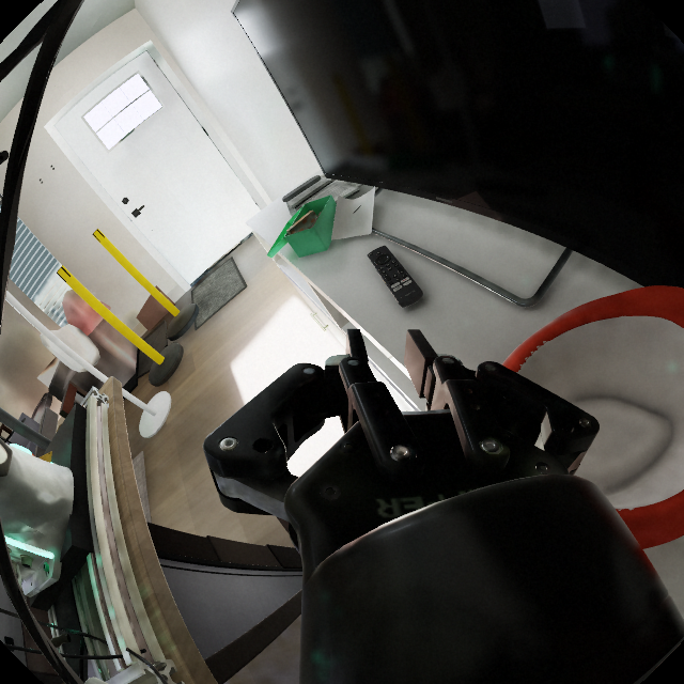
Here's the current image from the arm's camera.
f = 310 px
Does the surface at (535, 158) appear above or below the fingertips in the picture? Above.
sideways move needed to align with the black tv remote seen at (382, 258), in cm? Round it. Right 6 centimeters.
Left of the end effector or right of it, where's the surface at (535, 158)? Right.
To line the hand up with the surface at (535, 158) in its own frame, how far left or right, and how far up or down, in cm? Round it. Right 21 centimeters, up 15 centimeters.
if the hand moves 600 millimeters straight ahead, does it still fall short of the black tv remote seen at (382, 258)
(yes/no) No.
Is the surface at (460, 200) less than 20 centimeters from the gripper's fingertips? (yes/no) No.
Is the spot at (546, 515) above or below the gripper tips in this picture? Below.
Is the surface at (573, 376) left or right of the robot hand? Right.
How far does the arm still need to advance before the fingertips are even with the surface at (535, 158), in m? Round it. 0.17 meters.
